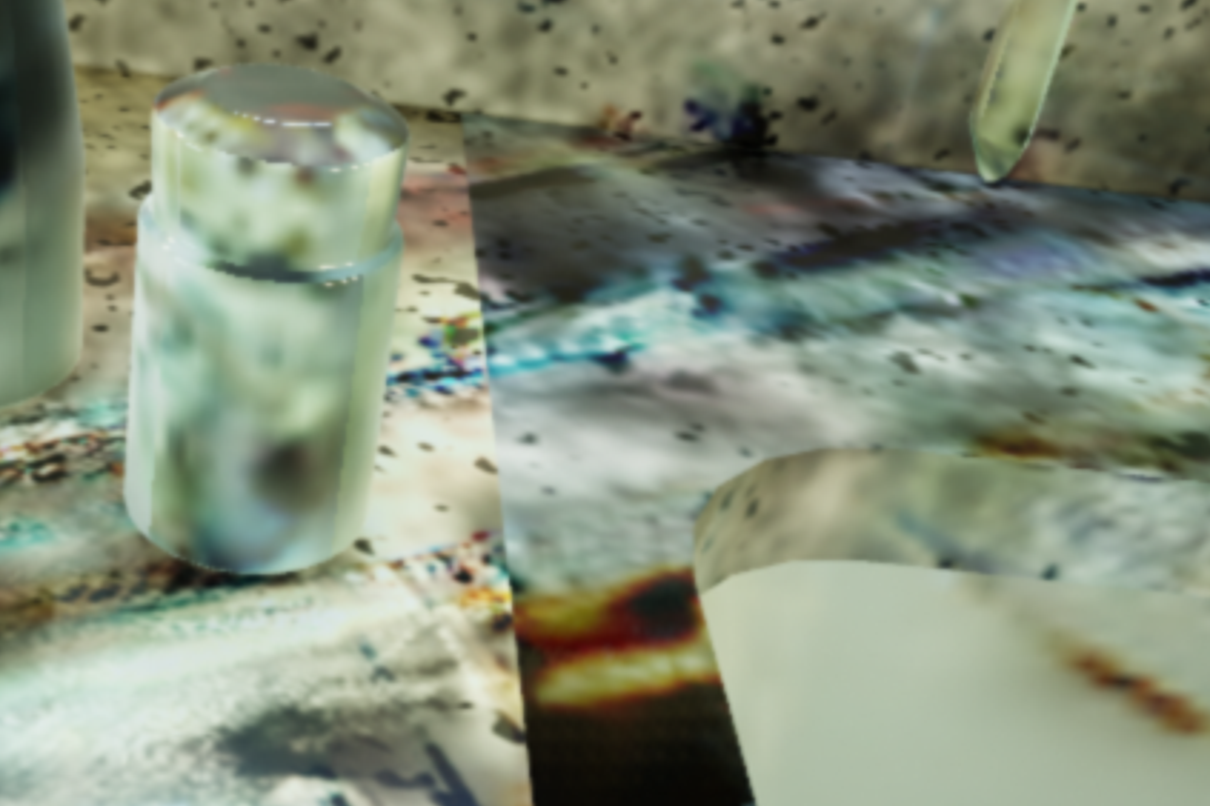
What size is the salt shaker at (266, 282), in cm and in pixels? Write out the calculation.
Physical size ≈ 8.6 cm
Edges: (246, 574), (282, 66)
Apparent size = sqrt((282 - 246)^2 + (574 - 66)^2) = 509 px
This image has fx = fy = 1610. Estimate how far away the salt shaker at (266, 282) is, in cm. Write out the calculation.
Depth = focal length * physical size / apparent size = 1610 * 8.6 / 509 = 27.2 cm
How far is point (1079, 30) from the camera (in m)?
0.482
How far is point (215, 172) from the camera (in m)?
0.247
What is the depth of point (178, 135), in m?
0.250
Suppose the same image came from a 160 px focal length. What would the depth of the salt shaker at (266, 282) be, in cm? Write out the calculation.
Depth = focal length * physical size / apparent size = 160 * 8.6 / 509 = 2.7 cm
